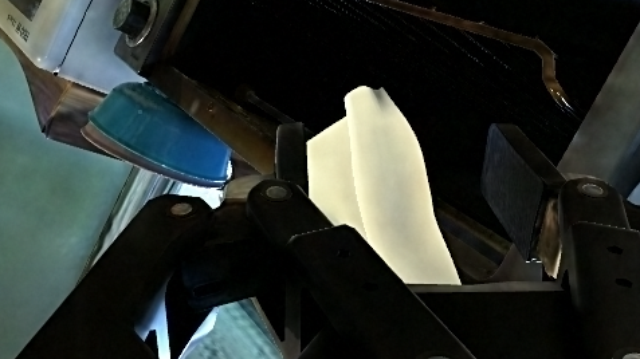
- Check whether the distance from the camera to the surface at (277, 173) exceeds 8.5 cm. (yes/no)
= yes
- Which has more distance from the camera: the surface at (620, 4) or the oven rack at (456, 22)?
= surface at (620, 4)
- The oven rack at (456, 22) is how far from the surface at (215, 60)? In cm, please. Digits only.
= 27.1
